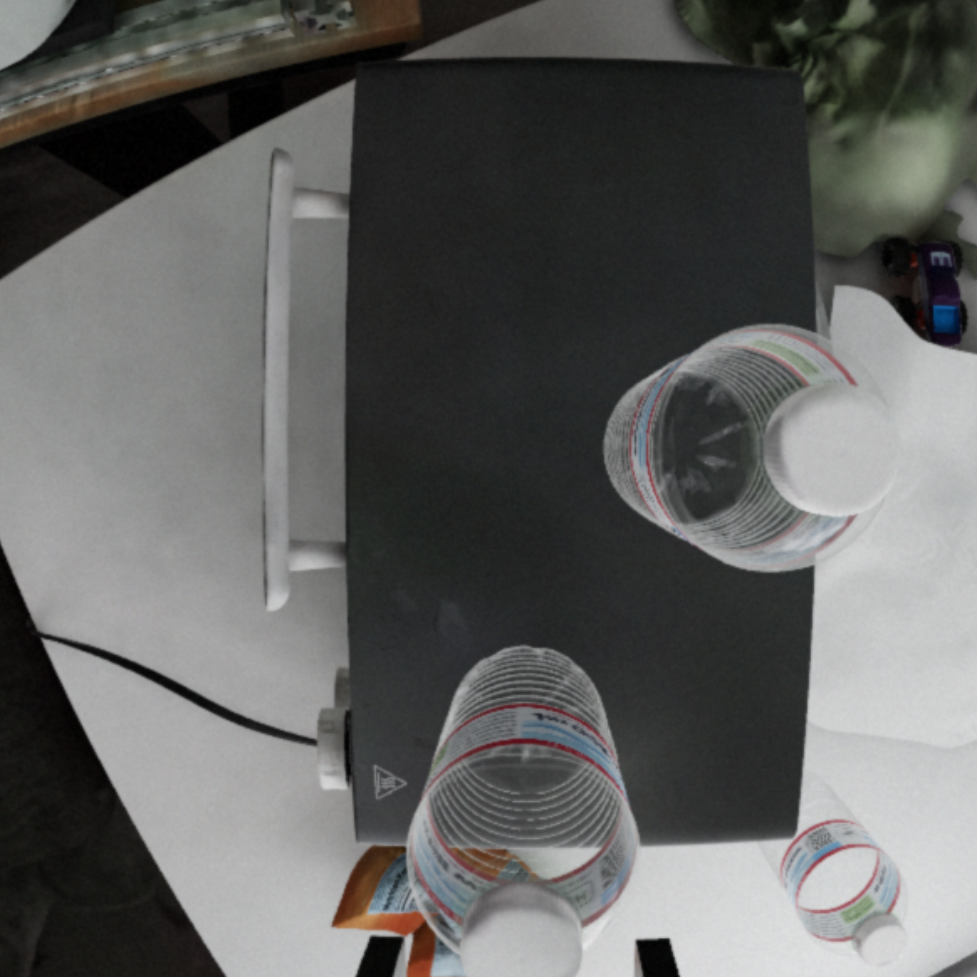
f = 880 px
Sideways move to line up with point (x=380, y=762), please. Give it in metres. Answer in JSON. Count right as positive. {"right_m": -0.064}
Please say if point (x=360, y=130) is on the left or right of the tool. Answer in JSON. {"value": "left"}
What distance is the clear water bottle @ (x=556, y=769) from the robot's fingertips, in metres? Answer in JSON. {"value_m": 0.056}
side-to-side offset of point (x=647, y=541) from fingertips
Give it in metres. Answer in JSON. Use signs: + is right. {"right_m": 0.050}
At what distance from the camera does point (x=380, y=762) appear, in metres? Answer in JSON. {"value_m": 0.370}
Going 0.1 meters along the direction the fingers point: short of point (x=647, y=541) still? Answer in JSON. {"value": true}
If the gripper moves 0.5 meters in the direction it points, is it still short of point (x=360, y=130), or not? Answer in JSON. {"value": false}
